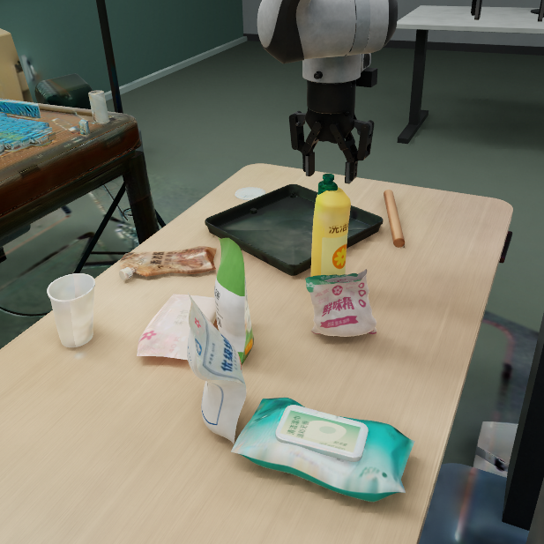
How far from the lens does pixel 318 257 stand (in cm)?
105.0

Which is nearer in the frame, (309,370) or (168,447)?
(168,447)

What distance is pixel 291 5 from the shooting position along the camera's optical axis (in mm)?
694

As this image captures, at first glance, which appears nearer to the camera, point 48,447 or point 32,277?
point 48,447

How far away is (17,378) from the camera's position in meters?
0.930

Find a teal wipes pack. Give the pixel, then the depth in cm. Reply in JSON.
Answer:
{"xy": [317, 448], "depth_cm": 73.6}

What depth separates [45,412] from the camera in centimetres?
86.9

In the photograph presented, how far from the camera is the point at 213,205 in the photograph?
1.441 m

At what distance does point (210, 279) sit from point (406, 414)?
468mm

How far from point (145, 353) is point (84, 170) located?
1.040 metres

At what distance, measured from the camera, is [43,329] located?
1036mm

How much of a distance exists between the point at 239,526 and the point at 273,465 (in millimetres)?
81

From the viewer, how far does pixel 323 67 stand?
86.0 cm

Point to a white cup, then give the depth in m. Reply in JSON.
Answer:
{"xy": [68, 316], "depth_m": 0.952}

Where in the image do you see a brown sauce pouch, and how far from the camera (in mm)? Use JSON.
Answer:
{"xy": [169, 261], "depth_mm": 1185}

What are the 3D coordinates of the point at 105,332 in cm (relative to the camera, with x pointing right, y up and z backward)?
(-28.5, -10.2, -102.4)

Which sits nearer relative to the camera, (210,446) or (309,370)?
(210,446)

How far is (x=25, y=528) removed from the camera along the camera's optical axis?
712 millimetres

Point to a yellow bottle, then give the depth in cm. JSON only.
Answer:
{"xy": [326, 264], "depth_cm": 104.9}

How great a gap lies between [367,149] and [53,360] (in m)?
0.604

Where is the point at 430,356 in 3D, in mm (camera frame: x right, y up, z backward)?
(246, -130, -958)
